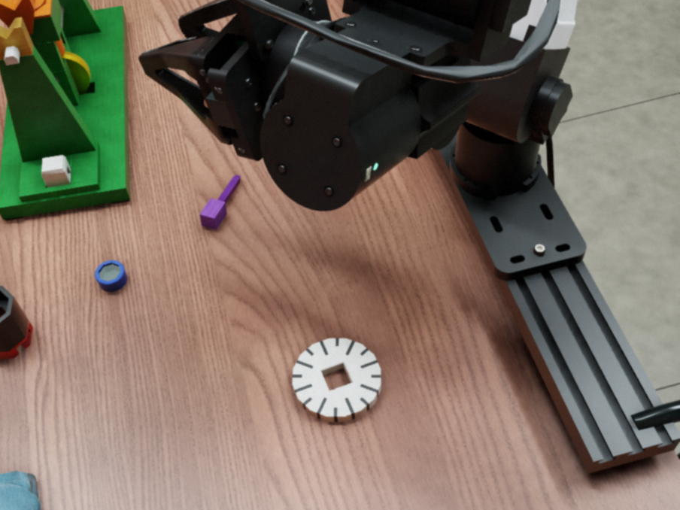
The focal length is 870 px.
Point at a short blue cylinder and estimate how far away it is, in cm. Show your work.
Pixel: (113, 277)
Edge pixels: (104, 261), (118, 290)
Size in pixels = sqrt((118 - 104)**2 + (290 - 261)**2) = 32 px
Real size ~ 2.6 cm
Depth = focal length * real size / size in pixels = 870 * 2.6 / 32 = 70.7 cm
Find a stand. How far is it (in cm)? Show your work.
Pixel: (49, 123)
Edge pixels: (31, 39), (64, 195)
Size in pixels = sqrt((64 - 31)**2 + (195 - 39)**2) = 159 px
Real size ~ 13.3 cm
Depth = focal length * real size / size in pixels = 870 * 13.3 / 159 = 72.8 cm
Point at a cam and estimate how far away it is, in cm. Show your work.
Pixel: (76, 65)
Edge pixels: (70, 52), (87, 88)
Size in pixels = sqrt((87 - 70)**2 + (88 - 52)**2) = 40 px
Real size ~ 3.8 cm
Depth = focal length * real size / size in pixels = 870 * 3.8 / 40 = 82.7 cm
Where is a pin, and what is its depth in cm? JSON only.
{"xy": [217, 208], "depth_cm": 72.8}
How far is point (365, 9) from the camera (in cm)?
44.3
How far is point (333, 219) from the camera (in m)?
0.730
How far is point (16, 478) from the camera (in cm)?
59.8
